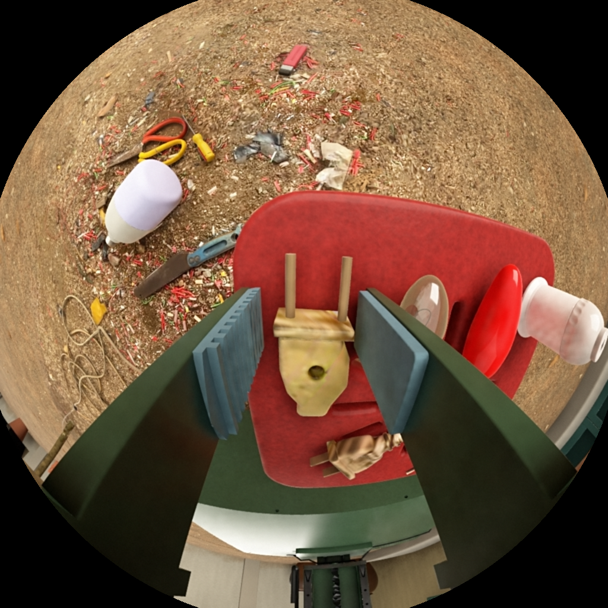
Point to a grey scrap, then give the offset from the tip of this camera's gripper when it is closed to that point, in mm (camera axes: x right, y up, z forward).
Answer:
(265,138), offset (-59, 256, 185)

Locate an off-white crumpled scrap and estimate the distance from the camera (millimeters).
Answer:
(336, 164), 283 millimeters

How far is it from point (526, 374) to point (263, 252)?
86.3cm

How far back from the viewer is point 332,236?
0.077 metres

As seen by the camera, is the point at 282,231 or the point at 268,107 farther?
the point at 268,107

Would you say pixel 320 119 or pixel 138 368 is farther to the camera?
pixel 138 368

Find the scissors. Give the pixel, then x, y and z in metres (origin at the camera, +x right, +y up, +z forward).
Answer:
(172,142), at (-0.220, 0.271, 0.254)

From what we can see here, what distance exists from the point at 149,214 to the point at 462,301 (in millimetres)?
347

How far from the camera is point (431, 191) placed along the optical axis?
11.57 inches

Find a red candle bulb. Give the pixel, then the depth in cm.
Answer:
[497, 341], 6.8 cm

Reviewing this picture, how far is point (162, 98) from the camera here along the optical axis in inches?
8.92

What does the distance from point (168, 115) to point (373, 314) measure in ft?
1.545

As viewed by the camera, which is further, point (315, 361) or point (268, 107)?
point (268, 107)

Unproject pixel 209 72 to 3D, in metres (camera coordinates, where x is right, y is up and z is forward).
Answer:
(-0.171, 0.422, 0.215)

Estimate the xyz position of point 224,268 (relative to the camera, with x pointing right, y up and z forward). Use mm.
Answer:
(-127, 58, 337)

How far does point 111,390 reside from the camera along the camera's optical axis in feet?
1.445

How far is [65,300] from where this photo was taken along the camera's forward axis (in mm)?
347

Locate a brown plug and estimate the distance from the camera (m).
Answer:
(366, 447), 0.100 m

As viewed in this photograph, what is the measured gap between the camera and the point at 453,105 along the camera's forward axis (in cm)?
22.9

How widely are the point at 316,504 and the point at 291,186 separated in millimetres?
428

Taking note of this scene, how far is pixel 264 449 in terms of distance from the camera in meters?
0.116

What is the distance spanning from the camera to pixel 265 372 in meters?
0.096

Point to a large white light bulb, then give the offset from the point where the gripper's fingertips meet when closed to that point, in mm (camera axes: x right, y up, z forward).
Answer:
(132,218), offset (-241, 124, 145)
